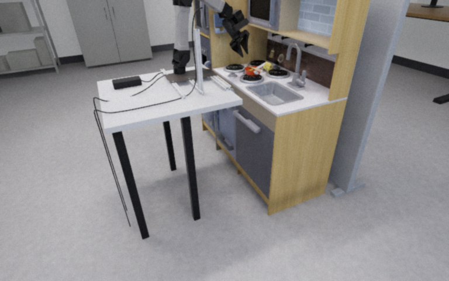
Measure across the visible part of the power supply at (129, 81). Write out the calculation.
Actual size ≈ 13.1 cm
Endpoints: (112, 84), (141, 80)
Apparent size = √((141 − 112)² + (84 − 80)²) = 29 px
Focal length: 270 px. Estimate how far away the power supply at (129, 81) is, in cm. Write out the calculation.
Depth = focal length × actual size / apparent size = 270 × 13.1 / 29 = 122.0 cm
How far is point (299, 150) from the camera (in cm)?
128.3
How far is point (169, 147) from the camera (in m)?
1.677
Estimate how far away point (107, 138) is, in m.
2.142
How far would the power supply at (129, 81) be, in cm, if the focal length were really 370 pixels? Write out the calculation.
Depth = focal length × actual size / apparent size = 370 × 13.1 / 29 = 167.1 cm
